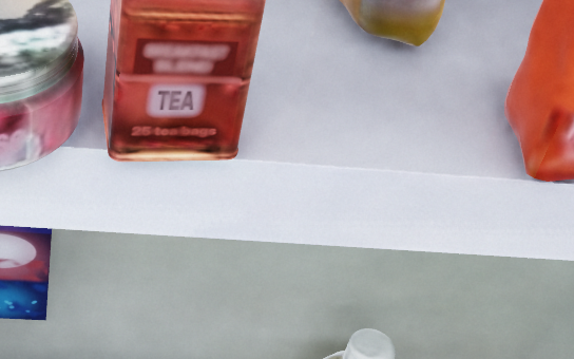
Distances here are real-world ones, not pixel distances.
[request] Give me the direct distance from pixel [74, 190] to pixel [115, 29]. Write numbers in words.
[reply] three inches
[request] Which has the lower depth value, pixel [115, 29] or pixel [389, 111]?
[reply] pixel [115, 29]
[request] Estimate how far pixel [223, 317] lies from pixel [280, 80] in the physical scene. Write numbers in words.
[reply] fourteen inches
